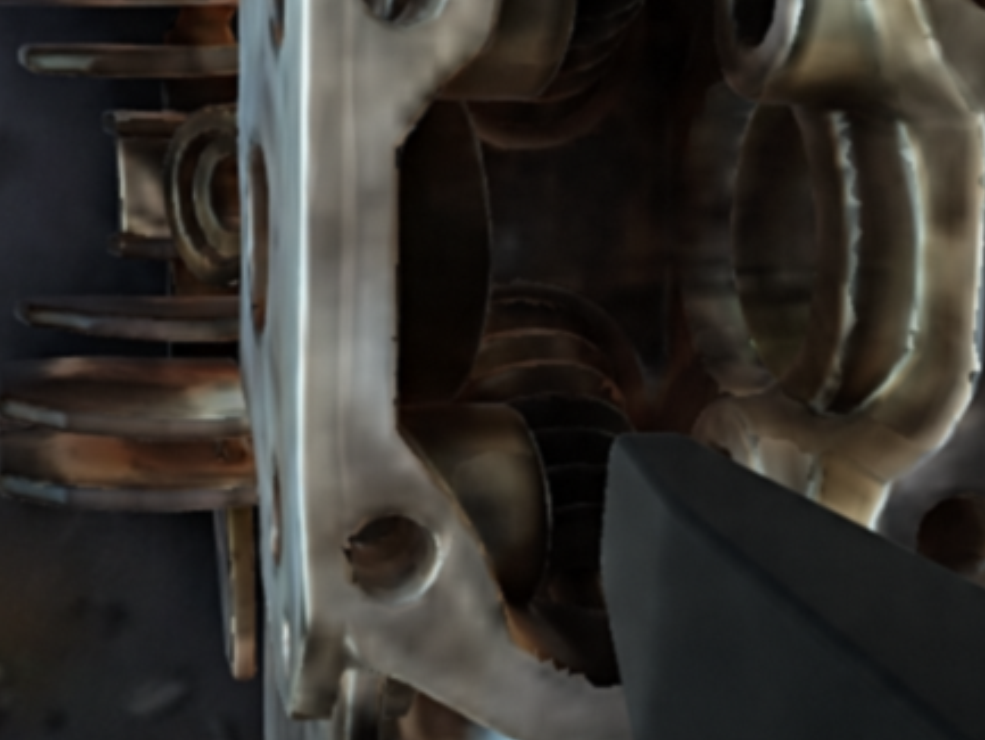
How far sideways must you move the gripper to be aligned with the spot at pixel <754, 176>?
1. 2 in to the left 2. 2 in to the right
2
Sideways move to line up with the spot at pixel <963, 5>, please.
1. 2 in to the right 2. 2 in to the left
1
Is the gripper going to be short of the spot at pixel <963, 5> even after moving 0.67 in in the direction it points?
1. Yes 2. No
1
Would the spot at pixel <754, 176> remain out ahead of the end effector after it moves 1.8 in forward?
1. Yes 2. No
1
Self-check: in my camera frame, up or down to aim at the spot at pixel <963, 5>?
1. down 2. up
2
